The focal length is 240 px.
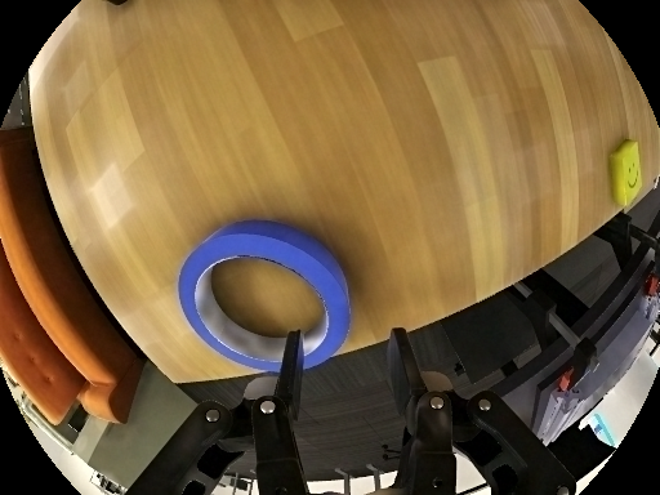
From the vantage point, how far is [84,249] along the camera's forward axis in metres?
0.14

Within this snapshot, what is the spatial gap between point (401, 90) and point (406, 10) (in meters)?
0.05

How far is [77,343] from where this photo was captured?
0.67 m

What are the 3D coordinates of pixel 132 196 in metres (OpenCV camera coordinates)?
(-0.132, -0.034, 0.120)

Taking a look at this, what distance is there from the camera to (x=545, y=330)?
216 mm

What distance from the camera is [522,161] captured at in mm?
112

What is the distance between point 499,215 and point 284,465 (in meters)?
0.16

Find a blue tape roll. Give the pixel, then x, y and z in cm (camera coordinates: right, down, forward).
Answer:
[295, 246], at (-1.6, 0.0, 11.0)

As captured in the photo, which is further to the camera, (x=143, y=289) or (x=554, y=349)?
(x=554, y=349)

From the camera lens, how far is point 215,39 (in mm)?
86

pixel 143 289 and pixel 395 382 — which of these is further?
pixel 143 289

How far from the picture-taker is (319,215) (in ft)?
0.42

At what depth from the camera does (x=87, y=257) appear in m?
0.14

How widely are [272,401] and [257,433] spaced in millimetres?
13

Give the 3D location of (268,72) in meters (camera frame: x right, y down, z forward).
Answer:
(-0.031, -0.088, 0.097)

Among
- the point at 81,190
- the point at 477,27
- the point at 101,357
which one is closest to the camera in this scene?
the point at 477,27

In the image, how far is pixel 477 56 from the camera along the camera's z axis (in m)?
0.09

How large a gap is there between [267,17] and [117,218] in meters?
0.16
